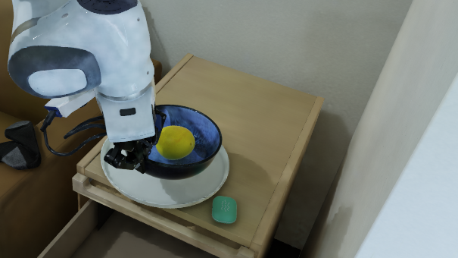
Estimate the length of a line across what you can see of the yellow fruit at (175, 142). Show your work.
Actual size ≈ 6.5 cm
Edges: (169, 159), (182, 126)
Size in pixels = √((182 − 169)² + (159 − 126)²) = 35 px
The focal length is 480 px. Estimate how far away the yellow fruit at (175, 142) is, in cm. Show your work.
Distance = focal length × actual size ÷ size in pixels = 480 × 6.5 ÷ 35 = 89.1 cm
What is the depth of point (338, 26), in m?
1.179
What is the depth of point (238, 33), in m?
1.307
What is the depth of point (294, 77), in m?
1.302
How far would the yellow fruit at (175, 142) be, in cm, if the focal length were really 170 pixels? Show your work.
Distance = focal length × actual size ÷ size in pixels = 170 × 6.5 ÷ 35 = 31.6 cm
